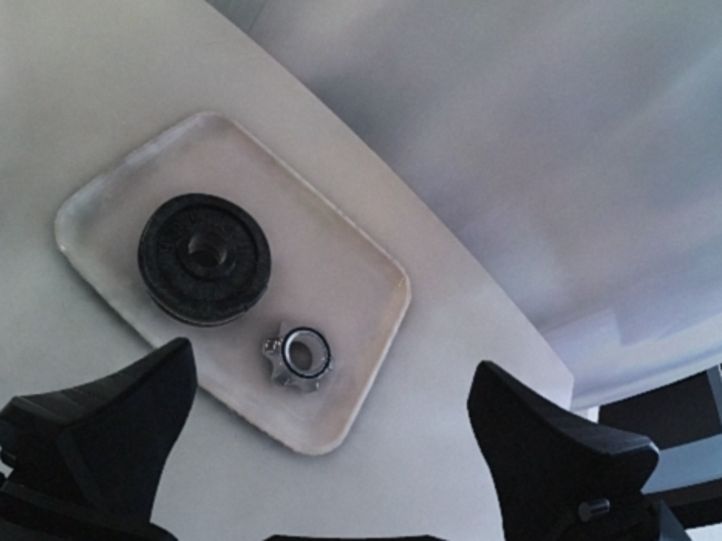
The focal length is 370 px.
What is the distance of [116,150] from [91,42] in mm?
163

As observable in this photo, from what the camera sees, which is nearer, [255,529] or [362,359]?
[255,529]

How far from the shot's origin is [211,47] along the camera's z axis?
1.149 ft

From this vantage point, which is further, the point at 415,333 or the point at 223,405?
the point at 415,333

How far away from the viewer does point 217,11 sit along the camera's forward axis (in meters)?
0.38

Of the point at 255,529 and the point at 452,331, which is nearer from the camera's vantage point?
the point at 255,529

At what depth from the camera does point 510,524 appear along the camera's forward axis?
0.274 feet

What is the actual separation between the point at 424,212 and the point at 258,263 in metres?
0.24

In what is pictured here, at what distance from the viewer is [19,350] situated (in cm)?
15.7

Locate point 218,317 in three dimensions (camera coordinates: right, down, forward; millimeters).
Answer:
(-87, 29, 214)

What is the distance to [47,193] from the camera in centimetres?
20.0

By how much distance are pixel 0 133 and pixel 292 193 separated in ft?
0.90

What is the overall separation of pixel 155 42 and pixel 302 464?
1.427 feet

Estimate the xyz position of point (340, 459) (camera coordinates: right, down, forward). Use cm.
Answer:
(-1.5, 14.1, 25.0)

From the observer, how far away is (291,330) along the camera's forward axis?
0.823 feet

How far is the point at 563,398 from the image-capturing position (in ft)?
1.44

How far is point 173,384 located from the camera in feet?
0.33
